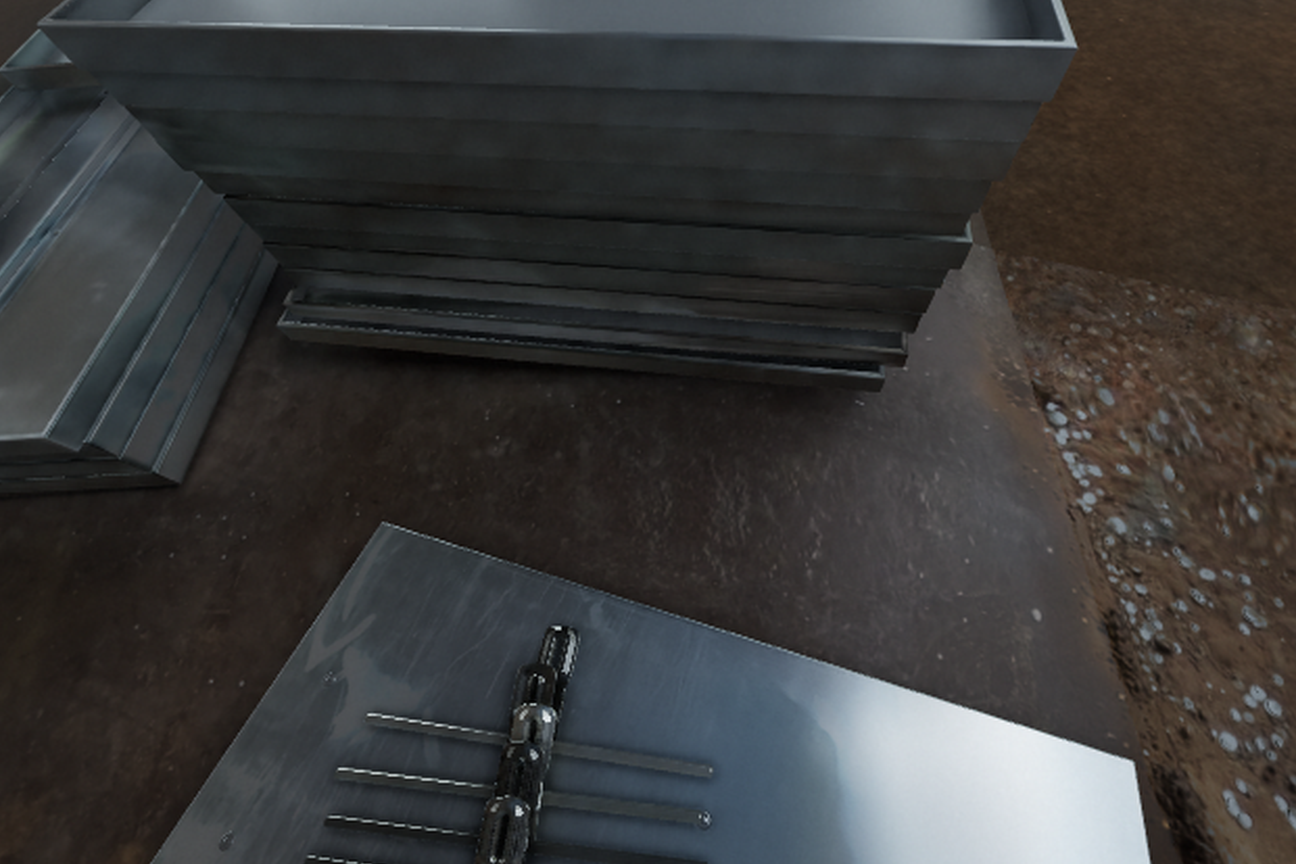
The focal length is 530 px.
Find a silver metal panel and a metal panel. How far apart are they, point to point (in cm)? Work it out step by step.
Silver metal panel: pixel (986, 808), depth ≈ 36.6 cm
Metal panel: pixel (182, 122), depth ≈ 39.3 cm
Difference in the image plane ≈ 75.7 cm
Depth difference = 39.3 − 36.6 = 2.7 cm
Distance = √(difference in the image plane² + depth difference²) = √(75.7² + 2.7²) = 75.7 cm
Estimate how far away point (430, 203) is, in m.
0.44
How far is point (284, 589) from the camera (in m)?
0.50
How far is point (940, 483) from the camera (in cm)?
51.1
